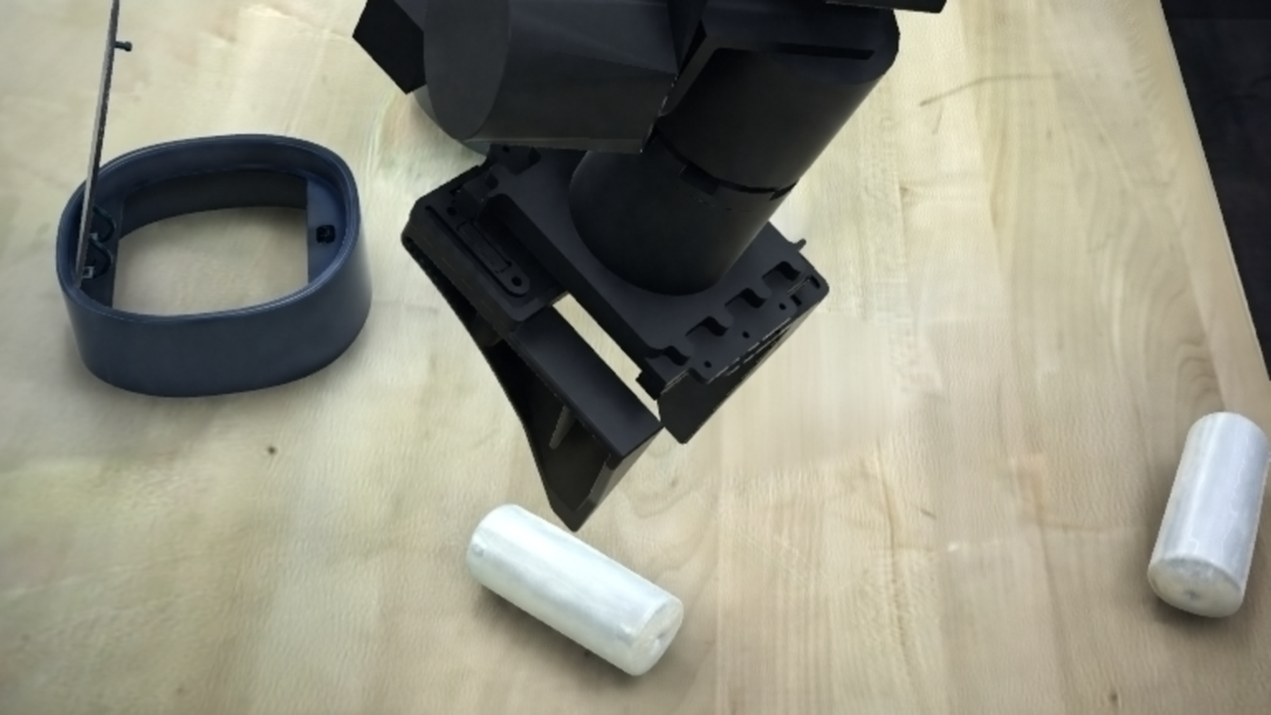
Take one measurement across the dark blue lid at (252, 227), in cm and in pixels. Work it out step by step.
Real span ~ 12.5 cm
Opposite edges: (80, 185), (368, 255)
Span in the image = sqrt((368 - 80)**2 + (255 - 185)**2) = 296 px
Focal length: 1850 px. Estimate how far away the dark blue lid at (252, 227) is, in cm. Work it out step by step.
Distance = focal length * real span / span in the image = 1850 * 12.5 / 296 = 78.1 cm
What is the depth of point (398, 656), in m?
0.687
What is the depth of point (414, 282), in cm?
84.6
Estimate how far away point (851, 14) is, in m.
0.498
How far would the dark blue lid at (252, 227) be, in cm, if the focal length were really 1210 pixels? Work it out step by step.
Distance = focal length * real span / span in the image = 1210 * 12.5 / 296 = 51.1 cm
